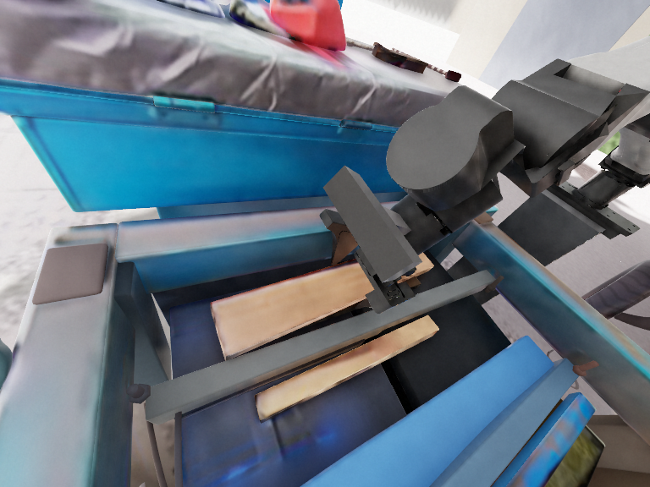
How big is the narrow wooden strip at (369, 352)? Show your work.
Physical size: about 24.2 cm
Edges: (257, 409), (432, 321)
Size in pixels = sqrt((432 - 257)^2 + (409 - 321)^2) = 196 px
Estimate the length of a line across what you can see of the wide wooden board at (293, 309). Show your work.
Physical size: about 6.3 cm
Edges: (284, 279), (300, 328)
Size in pixels = sqrt((300 - 284)^2 + (328 - 279)^2) = 52 px
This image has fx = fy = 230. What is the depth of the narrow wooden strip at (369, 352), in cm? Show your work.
Distance from the camera = focal length * physical size / size in pixels = 230 * 24.2 / 196 = 28.4 cm
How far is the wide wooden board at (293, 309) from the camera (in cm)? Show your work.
Distance from the camera = focal length * physical size / size in pixels = 230 * 6.3 / 52 = 27.9 cm
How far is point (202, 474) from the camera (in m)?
0.201
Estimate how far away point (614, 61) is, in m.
0.176
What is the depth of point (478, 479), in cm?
21.8
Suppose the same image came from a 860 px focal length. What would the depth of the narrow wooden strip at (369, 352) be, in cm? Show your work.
Distance from the camera = focal length * physical size / size in pixels = 860 * 24.2 / 196 = 106.2 cm
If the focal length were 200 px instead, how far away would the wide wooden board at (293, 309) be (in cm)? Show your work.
Distance from the camera = focal length * physical size / size in pixels = 200 * 6.3 / 52 = 24.2 cm
